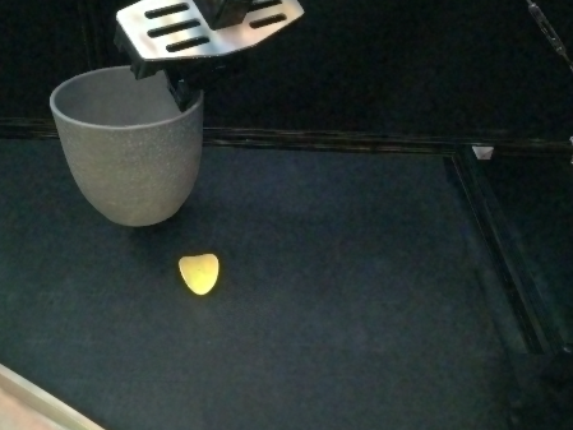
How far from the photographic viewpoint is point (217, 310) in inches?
19.37

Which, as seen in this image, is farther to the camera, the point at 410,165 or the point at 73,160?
the point at 410,165

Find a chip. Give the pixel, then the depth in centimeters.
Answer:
[199,282], 51.0 centimeters

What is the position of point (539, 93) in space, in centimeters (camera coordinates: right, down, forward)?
(30.0, -14.4, 68.8)

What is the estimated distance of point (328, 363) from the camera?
17.86 inches

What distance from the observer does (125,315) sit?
1.585 ft

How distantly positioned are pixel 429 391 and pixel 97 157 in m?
0.310

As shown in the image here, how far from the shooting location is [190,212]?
1.964ft

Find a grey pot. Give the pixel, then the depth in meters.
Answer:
(149, 166), 0.452 meters

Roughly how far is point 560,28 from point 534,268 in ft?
0.916

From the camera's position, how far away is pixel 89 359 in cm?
44.7

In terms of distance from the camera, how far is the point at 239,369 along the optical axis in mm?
445

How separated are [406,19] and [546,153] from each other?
0.800 feet

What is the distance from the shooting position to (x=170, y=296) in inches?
19.79

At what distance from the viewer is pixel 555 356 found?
418 mm

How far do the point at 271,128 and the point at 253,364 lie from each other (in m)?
0.341

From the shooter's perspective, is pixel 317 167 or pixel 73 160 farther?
pixel 317 167

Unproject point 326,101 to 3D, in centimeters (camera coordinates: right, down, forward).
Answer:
(4.8, -13.8, 70.1)

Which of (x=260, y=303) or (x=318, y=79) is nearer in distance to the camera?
(x=260, y=303)
